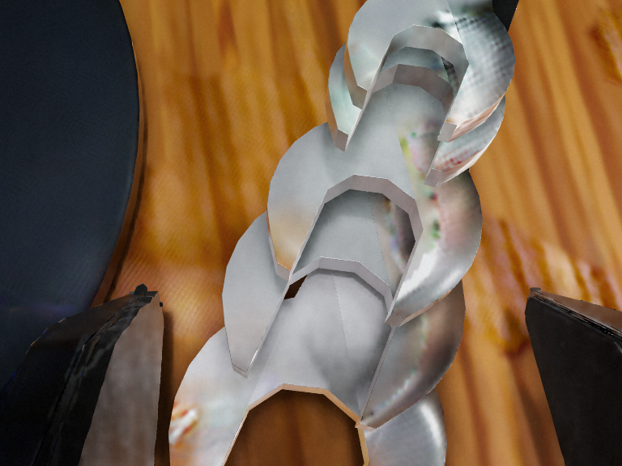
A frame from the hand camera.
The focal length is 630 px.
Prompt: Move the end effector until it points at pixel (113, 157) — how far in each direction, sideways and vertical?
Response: 4.2 cm to the left / 1.8 cm up

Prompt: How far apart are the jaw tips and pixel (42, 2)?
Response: 8.9 cm

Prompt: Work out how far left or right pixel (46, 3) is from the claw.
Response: 5.9 cm to the left

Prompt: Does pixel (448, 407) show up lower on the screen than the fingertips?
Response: yes

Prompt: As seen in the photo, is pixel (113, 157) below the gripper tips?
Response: no

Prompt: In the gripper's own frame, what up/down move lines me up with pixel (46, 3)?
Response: 4.2 cm up

